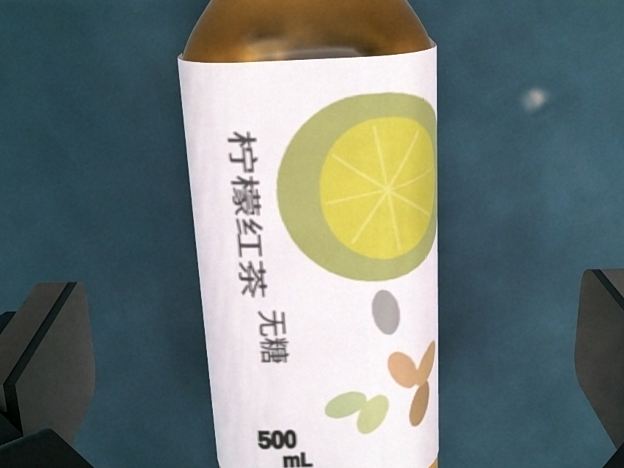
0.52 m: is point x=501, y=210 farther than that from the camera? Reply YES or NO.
NO
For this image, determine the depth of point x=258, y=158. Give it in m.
Roughly 0.193 m
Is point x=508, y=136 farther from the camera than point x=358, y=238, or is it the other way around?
Point x=508, y=136
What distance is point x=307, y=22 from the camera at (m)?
Roughly 0.188 m
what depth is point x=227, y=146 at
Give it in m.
Roughly 0.193 m
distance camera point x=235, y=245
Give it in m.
Roughly 0.201 m
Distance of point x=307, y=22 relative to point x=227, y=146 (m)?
Roughly 0.032 m
